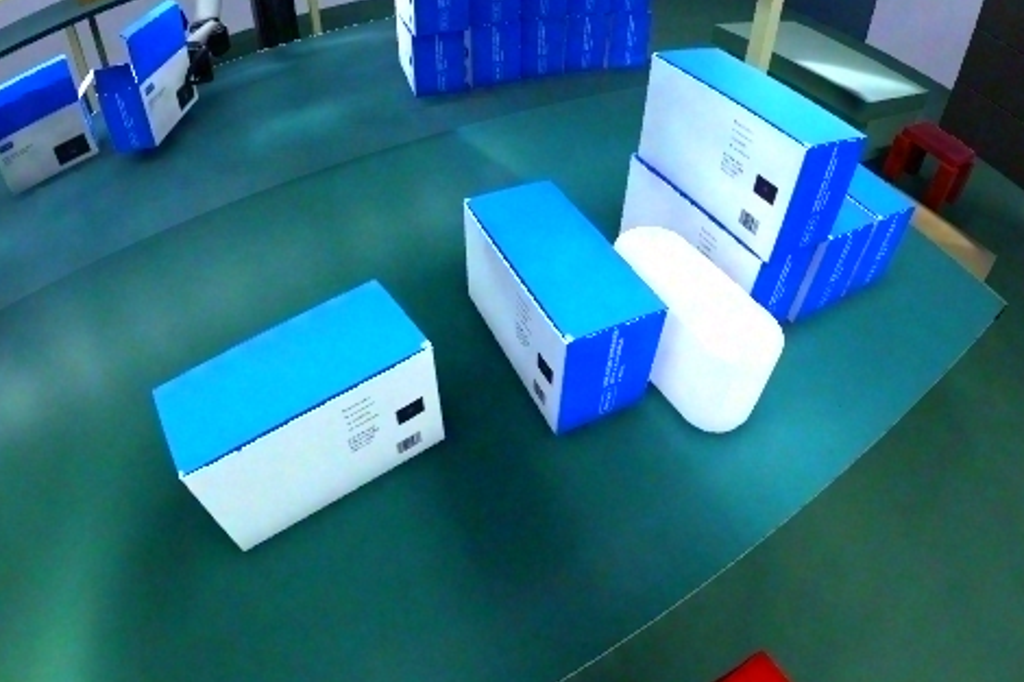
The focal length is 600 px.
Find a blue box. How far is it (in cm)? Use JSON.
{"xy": [571, 343], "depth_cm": 38.5}
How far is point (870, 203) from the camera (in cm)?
51.4
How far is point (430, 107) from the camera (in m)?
0.838
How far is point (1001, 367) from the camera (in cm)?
152.3
